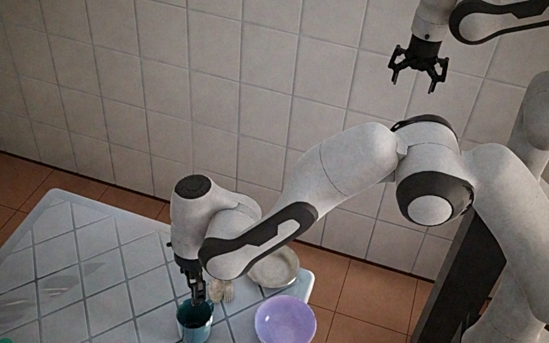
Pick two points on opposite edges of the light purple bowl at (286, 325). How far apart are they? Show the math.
Actual size: about 14.8 cm
Edges: (254, 319), (315, 319)
Apparent size = 315 - 254 = 61 px
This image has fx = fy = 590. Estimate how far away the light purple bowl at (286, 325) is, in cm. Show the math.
Distance from the camera = focal length * actual size / apparent size = 590 * 14.8 / 61 = 143.1 cm
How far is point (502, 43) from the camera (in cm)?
176.9
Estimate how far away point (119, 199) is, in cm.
278.5
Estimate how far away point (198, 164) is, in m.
2.549
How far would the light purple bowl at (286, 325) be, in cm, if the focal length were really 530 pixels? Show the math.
Distance from the camera = focal length * actual size / apparent size = 530 * 14.8 / 61 = 128.6 cm
